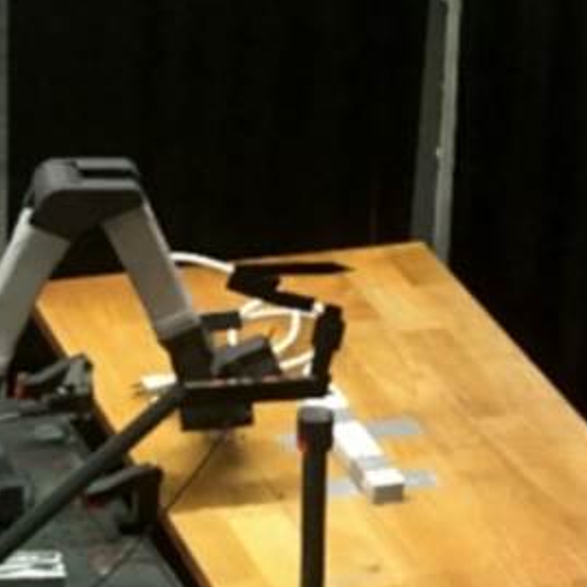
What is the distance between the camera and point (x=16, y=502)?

~4.0 meters

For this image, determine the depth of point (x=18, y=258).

~3.9 meters

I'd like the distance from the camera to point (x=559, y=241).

~4.4 meters

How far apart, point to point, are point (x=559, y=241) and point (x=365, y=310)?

~0.3 meters

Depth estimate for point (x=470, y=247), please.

~4.8 meters

